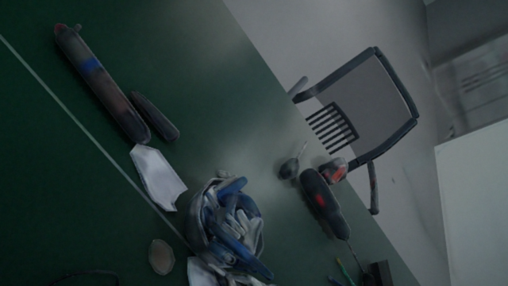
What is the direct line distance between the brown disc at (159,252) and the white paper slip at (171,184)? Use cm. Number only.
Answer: 11.2
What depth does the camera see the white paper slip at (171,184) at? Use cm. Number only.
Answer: 70.6
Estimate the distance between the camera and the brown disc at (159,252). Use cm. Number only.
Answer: 63.6
